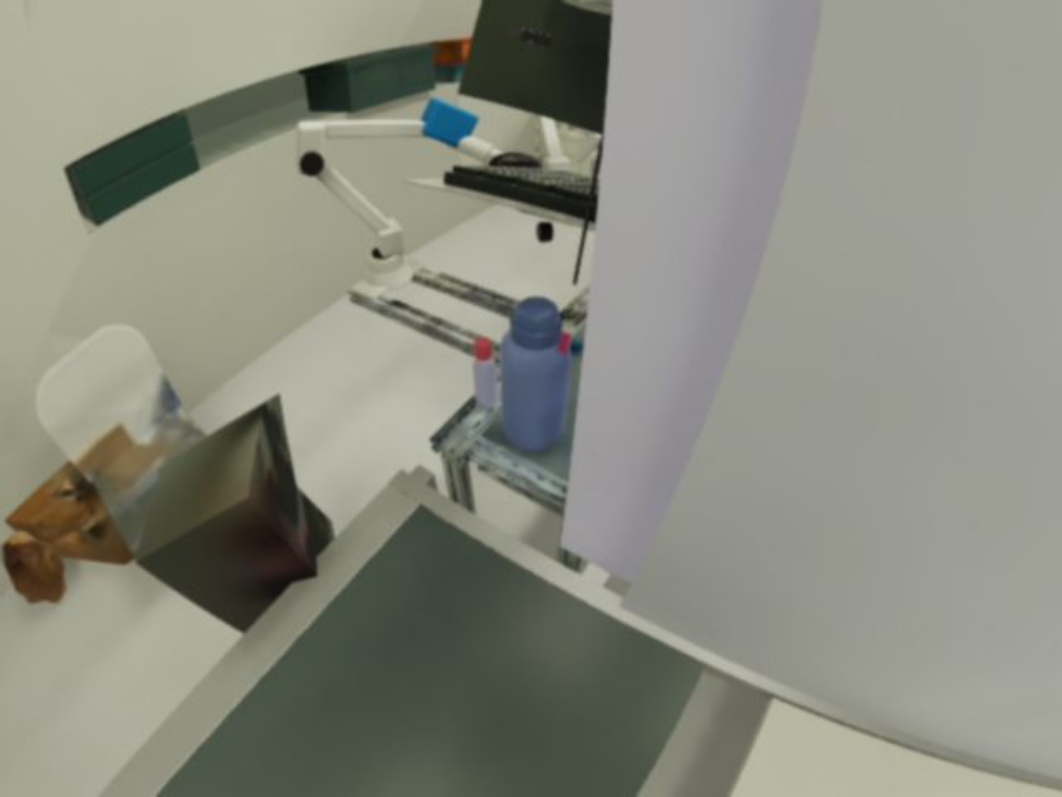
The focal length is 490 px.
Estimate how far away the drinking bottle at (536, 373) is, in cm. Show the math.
Actual size ≈ 8.7 cm
Edges: (499, 373), (569, 373)
Size in the image = 569 − 499 = 70 px
Distance from the camera = focal length × actual size / size in the image = 490 × 8.7 / 70 = 60.9 cm
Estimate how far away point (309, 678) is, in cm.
45.4
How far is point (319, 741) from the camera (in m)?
0.40
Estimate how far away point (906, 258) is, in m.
0.17
